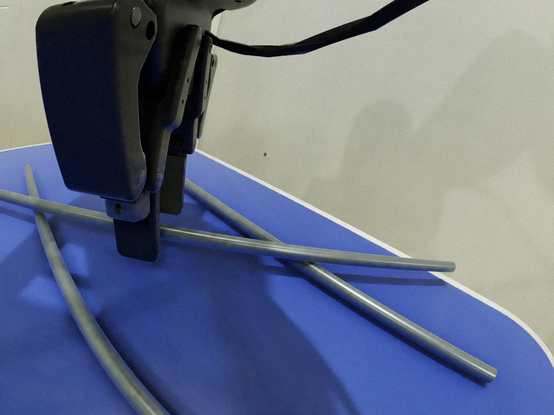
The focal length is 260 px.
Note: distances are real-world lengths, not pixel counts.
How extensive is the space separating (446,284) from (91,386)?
224 millimetres

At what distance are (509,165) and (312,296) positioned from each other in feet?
1.154

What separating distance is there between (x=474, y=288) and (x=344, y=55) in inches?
17.29

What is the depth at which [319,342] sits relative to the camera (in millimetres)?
106

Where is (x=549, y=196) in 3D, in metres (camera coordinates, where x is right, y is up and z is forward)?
(0.394, 0.015, 0.225)

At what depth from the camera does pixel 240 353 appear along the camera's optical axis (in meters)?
0.093

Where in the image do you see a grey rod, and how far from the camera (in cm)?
(117, 375), 6.1 cm

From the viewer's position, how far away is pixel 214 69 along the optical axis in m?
0.153

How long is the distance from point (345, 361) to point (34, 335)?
135mm

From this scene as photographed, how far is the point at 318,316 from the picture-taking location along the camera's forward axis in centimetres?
12.1

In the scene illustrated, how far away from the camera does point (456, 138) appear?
30.1cm

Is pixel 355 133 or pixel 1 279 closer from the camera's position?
pixel 1 279

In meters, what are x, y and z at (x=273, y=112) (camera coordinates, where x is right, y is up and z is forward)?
(-0.007, 0.184, 0.476)

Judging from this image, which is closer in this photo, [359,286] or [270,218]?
[359,286]

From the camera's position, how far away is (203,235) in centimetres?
13.5

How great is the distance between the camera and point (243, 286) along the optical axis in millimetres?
131

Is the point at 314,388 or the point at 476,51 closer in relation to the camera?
the point at 314,388

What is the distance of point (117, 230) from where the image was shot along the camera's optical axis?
0.334 feet
